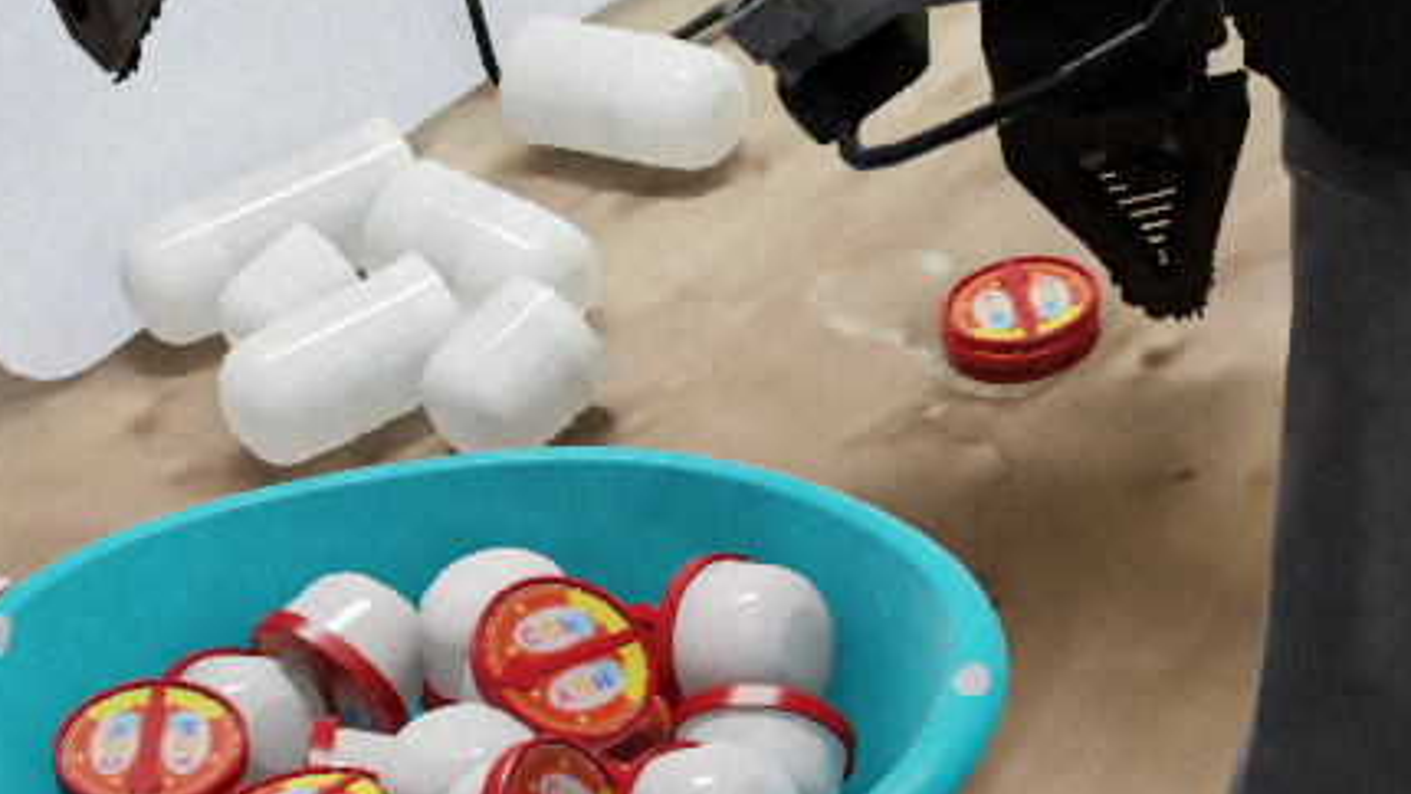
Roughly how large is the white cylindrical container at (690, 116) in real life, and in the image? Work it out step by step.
Physical size ≈ 4.4 cm
Edges: (620, 91), (744, 122)
Size in the image = √((744 − 620)² + (122 − 91)²) = 128 px
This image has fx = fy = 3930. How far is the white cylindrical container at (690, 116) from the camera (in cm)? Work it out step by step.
Distance = focal length × physical size ÷ size in the image = 3930 × 4.4 ÷ 128 = 135.1 cm
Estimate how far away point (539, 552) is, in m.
1.09
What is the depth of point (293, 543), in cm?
107.8
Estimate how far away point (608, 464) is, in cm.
107.6
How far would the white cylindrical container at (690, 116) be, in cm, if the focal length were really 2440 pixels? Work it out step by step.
Distance = focal length × physical size ÷ size in the image = 2440 × 4.4 ÷ 128 = 83.9 cm
